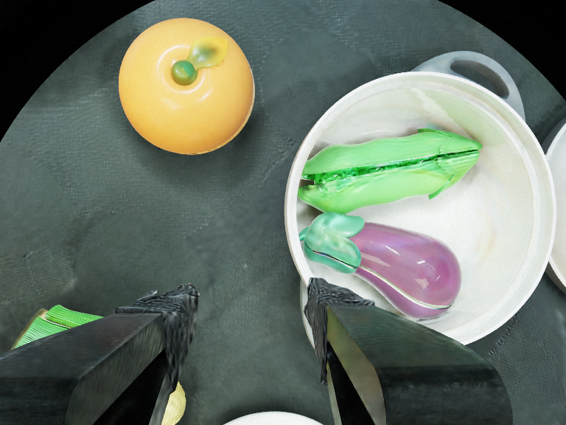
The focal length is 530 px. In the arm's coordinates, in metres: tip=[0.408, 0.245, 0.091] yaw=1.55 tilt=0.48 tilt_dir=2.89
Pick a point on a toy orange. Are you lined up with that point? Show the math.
Toy orange: pixel (166, 97)
Going straight down, the gripper lands at: (240, 264)
Offset right in the image ≈ -0.031 m
Offset up in the image ≈ 0.071 m
Image right, in the arm's axes = (cos(yaw), sin(yaw)) = (cos(1.55), sin(1.55)) = (0.021, 1.000)
Image up, in the arm's axes = (-sin(yaw), cos(yaw)) = (-1.000, 0.021)
Move = offset right · image right + offset up · image up = -0.031 · (0.021, 1.000) + 0.071 · (-1.000, 0.021) = (-0.072, -0.030) m
New position = tip + move = (0.408, 0.245) + (-0.072, -0.030) = (0.336, 0.215) m
Distance to move = √((-0.072)² + (-0.030)²) = 0.078 m
Lined up (within 0.02 m)? 0.078 ≥ 0.02, so no
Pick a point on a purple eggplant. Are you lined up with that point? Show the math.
Purple eggplant: pixel (416, 269)
Going straight down, the gripper lands at: (240, 264)
Offset right in the image ≈ 0.077 m
Offset up in the image ≈ 0.000 m
Image right, in the arm's axes = (cos(yaw), sin(yaw)) = (cos(1.55), sin(1.55)) = (0.021, 1.000)
Image up, in the arm's axes = (-sin(yaw), cos(yaw)) = (-1.000, 0.021)
Move = offset right · image right + offset up · image up = 0.077 · (0.021, 1.000) + 0.000 · (-1.000, 0.021) = (0.002, 0.077) m
New position = tip + move = (0.408, 0.245) + (0.002, 0.077) = (0.410, 0.322) m
Distance to move = √(0.002² + 0.077²) = 0.077 m
Lined up (within 0.02 m)? 0.077 ≥ 0.02, so no
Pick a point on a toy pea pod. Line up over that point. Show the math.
Toy pea pod: pixel (453, 145)
Going straight down, the gripper lands at: (240, 264)
Offset right in the image ≈ 0.099 m
Offset up in the image ≈ 0.057 m
Image right, in the arm's axes = (cos(yaw), sin(yaw)) = (cos(1.55), sin(1.55)) = (0.021, 1.000)
Image up, in the arm's axes = (-sin(yaw), cos(yaw)) = (-1.000, 0.021)
Move = offset right · image right + offset up · image up = 0.099 · (0.021, 1.000) + 0.057 · (-1.000, 0.021) = (-0.055, 0.100) m
New position = tip + move = (0.408, 0.245) + (-0.055, 0.100) = (0.353, 0.345) m
Distance to move = √((-0.055)² + 0.100²) = 0.114 m
Lined up before the move (within 0.02 m)? 0.114 ≥ 0.02, so no
